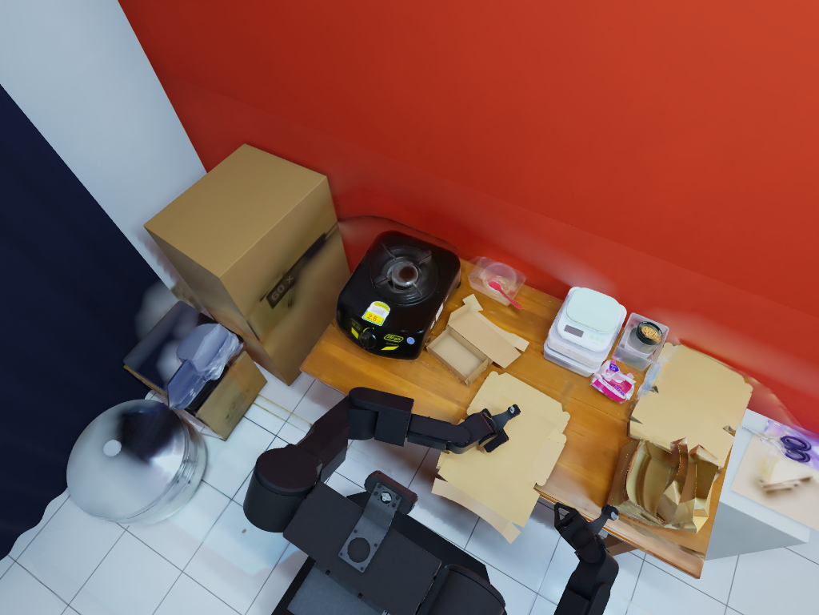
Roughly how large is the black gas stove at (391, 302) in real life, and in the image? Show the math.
True size ≈ 41.8 cm
Edge pixels: (364, 349), (428, 241)
Apparent size = √((428 - 364)² + (349 - 241)²) = 126 px
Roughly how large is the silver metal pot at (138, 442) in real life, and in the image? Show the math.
True size ≈ 49.5 cm
Edge pixels: (91, 422), (179, 509)
Apparent size = √((179 - 91)² + (509 - 422)²) = 124 px
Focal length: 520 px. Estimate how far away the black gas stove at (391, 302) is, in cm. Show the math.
Depth = focal length · true size / apparent size = 520 · 41.8 / 126 = 172.5 cm
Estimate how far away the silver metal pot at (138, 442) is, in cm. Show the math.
Depth = focal length · true size / apparent size = 520 · 49.5 / 124 = 207.6 cm
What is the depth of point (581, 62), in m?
1.059
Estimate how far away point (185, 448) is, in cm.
208.2
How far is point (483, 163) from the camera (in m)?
1.420
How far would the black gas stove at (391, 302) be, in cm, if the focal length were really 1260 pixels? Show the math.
Depth = focal length · true size / apparent size = 1260 · 41.8 / 126 = 418.0 cm
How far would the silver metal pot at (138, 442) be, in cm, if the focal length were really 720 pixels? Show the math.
Depth = focal length · true size / apparent size = 720 · 49.5 / 124 = 287.4 cm
